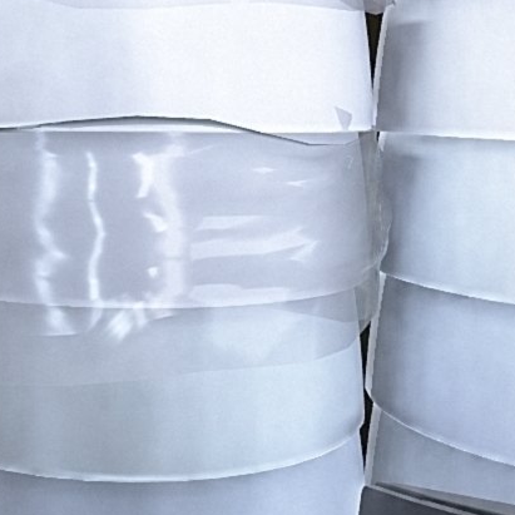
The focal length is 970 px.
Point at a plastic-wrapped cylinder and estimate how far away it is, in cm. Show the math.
Location: (30, 257)
Opposite edges: (130, 380), (147, 116)
Size in pixels = √((147 - 130)² + (380 - 116)²) = 265 px
Physical size ≈ 5.2 cm
Distance from the camera = focal length · physical size / size in pixels = 970 · 5.2 / 265 = 19.0 cm
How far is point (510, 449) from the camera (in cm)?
21.1
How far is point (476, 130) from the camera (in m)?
0.215
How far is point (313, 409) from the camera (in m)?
0.211
